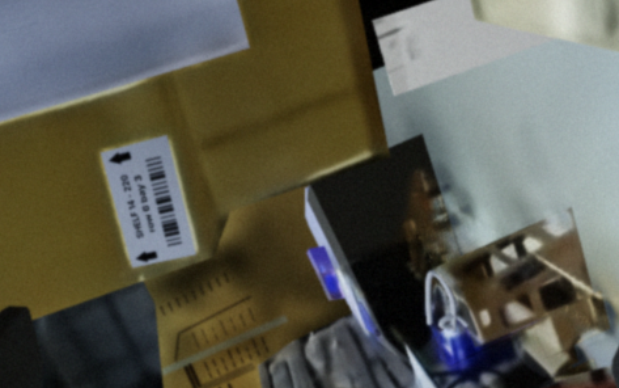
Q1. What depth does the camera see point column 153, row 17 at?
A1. 41.6 cm

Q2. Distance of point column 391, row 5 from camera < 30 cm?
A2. No

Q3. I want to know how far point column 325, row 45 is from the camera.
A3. 45.1 cm

